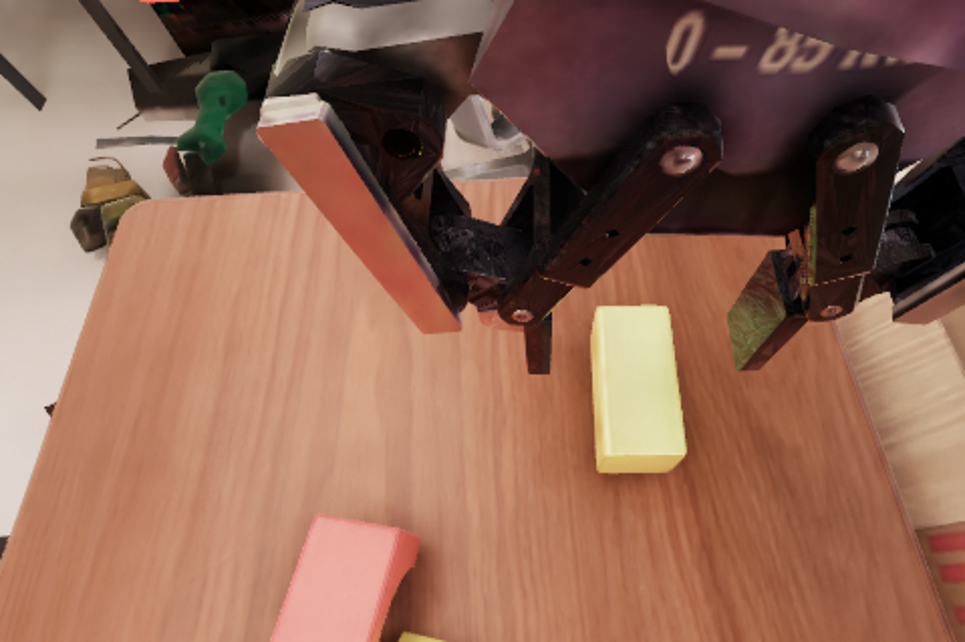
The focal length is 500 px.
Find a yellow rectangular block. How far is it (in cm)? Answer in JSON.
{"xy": [657, 445], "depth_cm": 17.4}
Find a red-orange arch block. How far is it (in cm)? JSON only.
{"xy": [343, 586], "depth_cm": 15.4}
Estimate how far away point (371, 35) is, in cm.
6.9
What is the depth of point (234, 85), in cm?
128.9
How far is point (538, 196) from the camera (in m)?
0.105
